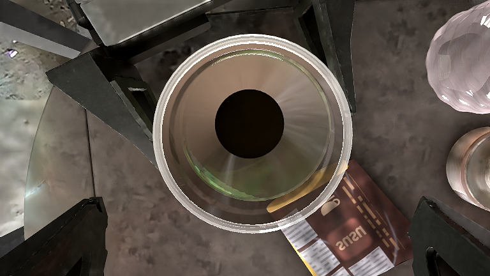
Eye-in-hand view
Q1. distance gripper fingertips→the clear cup near (x=241, y=89)?
(A) 19.8 cm
(B) 34.4 cm
(C) 11.4 cm
A1. C

Q2. tcp to point (x=340, y=227) along the approach axis, how far
(A) 4.1 cm
(B) 8.2 cm
(C) 5.8 cm
A2. B

Q3. how much to nudge the hand left or right for point (x=312, y=216)
(A) left: 4.1 cm
(B) right: 4.1 cm
A3. B

Q4. Determine the left-right offset of point (x=315, y=23) from the fingertips.
(A) left: 3.5 cm
(B) right: 3.5 cm
A4. B

Q5. can u tell if point (x=340, y=227) is left or right of gripper
(A) right
(B) left
A5. A

Q6. If the gripper moves 8 cm in the direction it points, is it still short of point (x=315, y=23), or not?
(A) No
(B) Yes
A6. B

